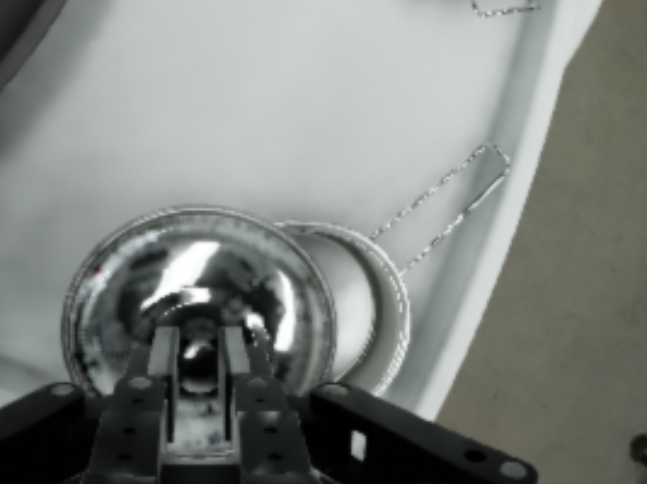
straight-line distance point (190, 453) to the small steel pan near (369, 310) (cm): 10.8
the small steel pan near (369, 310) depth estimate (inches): 10.5
